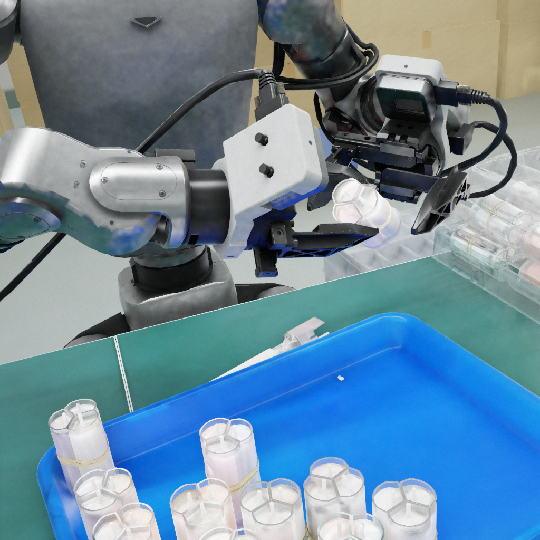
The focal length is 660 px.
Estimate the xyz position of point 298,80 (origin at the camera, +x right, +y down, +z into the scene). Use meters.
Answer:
(0.031, -0.203, 0.707)

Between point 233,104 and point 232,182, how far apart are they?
0.841 feet

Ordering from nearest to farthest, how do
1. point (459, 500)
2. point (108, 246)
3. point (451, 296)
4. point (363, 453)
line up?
point (108, 246), point (459, 500), point (363, 453), point (451, 296)

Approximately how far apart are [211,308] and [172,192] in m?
0.38

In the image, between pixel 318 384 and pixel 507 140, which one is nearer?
pixel 318 384

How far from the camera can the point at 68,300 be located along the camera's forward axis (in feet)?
7.62

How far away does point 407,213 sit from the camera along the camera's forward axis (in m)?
1.27

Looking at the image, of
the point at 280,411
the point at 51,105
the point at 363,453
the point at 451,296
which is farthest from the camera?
the point at 451,296

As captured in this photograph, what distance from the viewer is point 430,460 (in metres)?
0.47

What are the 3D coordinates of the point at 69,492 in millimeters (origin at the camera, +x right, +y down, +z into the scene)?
(-140, 156, 463)

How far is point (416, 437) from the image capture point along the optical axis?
1.595ft

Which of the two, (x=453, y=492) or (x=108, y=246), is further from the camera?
(x=453, y=492)

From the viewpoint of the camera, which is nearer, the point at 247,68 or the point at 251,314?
the point at 247,68

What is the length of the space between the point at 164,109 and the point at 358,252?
2.045 feet

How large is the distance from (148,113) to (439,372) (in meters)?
0.34

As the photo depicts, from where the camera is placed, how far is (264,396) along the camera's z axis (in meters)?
0.54

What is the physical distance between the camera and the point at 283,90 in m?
0.39

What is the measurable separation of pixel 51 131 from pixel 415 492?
0.29 meters

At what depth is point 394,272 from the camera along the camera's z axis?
28.56 inches

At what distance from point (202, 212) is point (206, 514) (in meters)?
0.17

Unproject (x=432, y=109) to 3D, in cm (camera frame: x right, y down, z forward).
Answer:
(12.6, -12.4, 50.9)

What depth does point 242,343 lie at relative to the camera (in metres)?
0.63

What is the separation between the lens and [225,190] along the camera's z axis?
411mm
